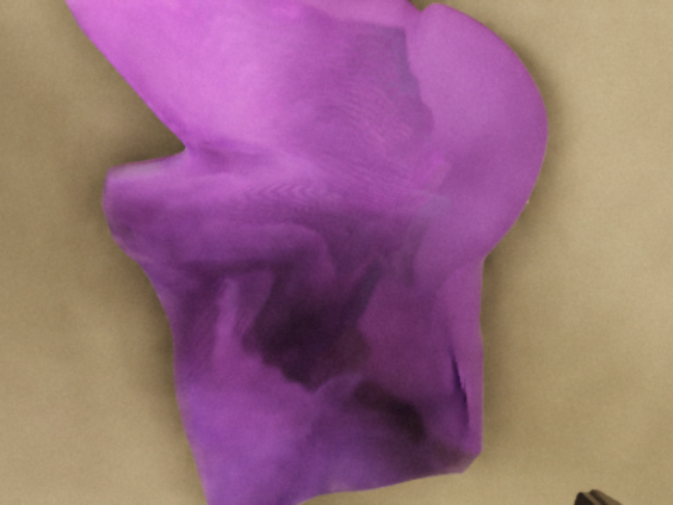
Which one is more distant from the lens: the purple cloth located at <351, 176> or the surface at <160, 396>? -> surface at <160, 396>
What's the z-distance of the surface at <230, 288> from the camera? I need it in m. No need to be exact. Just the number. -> 0.18
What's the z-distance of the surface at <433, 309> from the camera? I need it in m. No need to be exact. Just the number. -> 0.17
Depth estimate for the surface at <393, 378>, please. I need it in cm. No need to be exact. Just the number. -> 18
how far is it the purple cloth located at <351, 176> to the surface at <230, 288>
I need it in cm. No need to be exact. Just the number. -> 3
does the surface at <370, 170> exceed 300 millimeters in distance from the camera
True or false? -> false
